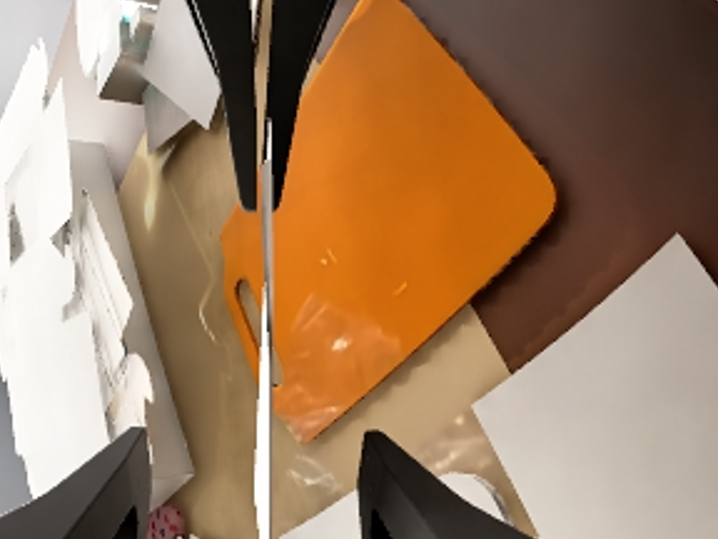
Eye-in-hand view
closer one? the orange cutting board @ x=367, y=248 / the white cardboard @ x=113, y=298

The orange cutting board is closer.

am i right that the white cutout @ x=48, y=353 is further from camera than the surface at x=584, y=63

Yes.

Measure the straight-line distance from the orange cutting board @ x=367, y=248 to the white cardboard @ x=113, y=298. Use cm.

It's about 18.5 cm.

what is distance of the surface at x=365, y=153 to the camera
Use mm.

Its depth is about 330 mm.

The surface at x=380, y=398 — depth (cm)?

32.5 cm.

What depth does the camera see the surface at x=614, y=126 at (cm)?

Close to 22.9 cm.

